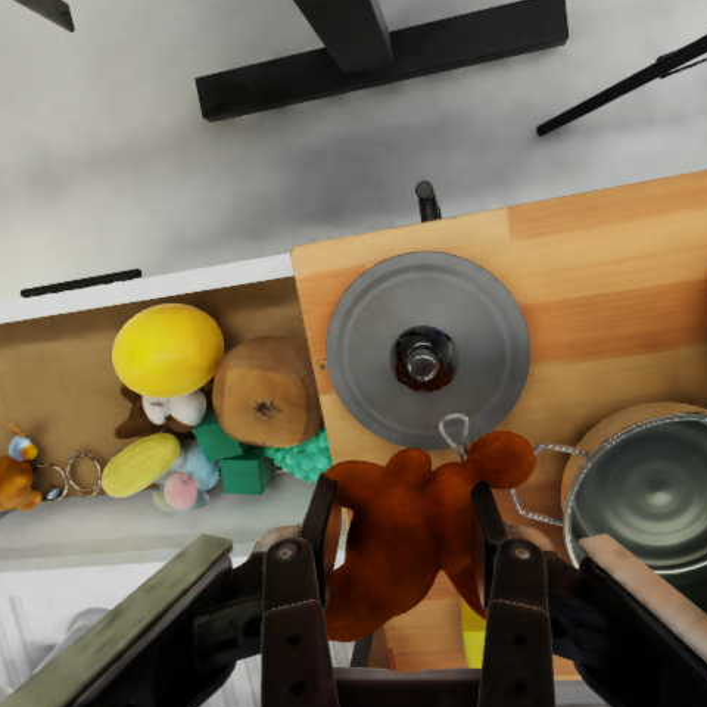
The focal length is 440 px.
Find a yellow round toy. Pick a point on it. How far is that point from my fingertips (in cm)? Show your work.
Where the fingertips would meet: pixel (402, 491), depth ≈ 15.7 cm
Yellow round toy: pixel (167, 332), depth ≈ 27.4 cm
Forward = object depth - fingertip depth = 27.4 - 15.7 = 11.7 cm
Right of the fingertips ≈ -14.5 cm
Down from the fingertips ≈ -4.9 cm
Distance = sqrt(forward^2 + right^2 + down^2) = sqrt(11.7^2 + (-14.5)^2 + (-4.9)^2) = 19.3 cm
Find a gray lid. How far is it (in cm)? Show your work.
Pixel: (472, 364)
Edge pixels: (355, 278), (499, 422)
Span in pixels = sqrt((499 - 355)^2 + (422 - 278)^2) = 204 px
Actual span ≈ 9.8 cm
Distance = focal length * actual span / span in pixels = 440 * 9.8 / 204 = 21.1 cm
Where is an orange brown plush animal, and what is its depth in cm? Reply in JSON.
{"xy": [398, 545], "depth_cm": 13.4}
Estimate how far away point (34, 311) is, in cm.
25.5
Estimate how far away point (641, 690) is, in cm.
9.6
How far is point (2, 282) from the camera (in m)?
0.89
